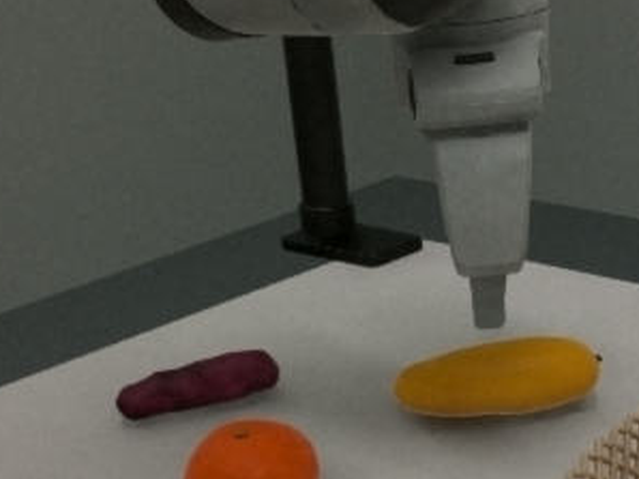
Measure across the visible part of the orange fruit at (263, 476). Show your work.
True span ≈ 7.2 cm
Edges: (184, 476), (318, 476)
Span in pixels = 318 − 184 = 134 px
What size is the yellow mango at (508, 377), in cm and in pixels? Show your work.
True span ≈ 12.8 cm
Edges: (395, 395), (597, 364)
Span in pixels = √((597 − 395)² + (395 − 364)²) = 204 px
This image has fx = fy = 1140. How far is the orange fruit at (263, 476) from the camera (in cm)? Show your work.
Depth = focal length × true span / span in pixels = 1140 × 7.2 / 134 = 61.3 cm
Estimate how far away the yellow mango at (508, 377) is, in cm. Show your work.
Depth = focal length × true span / span in pixels = 1140 × 12.8 / 204 = 71.5 cm
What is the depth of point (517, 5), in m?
0.596
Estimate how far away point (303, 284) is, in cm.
99.4
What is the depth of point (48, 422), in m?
0.790
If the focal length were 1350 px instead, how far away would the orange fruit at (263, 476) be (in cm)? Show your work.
Depth = focal length × true span / span in pixels = 1350 × 7.2 / 134 = 72.5 cm
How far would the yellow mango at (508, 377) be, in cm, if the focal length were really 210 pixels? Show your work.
Depth = focal length × true span / span in pixels = 210 × 12.8 / 204 = 13.2 cm
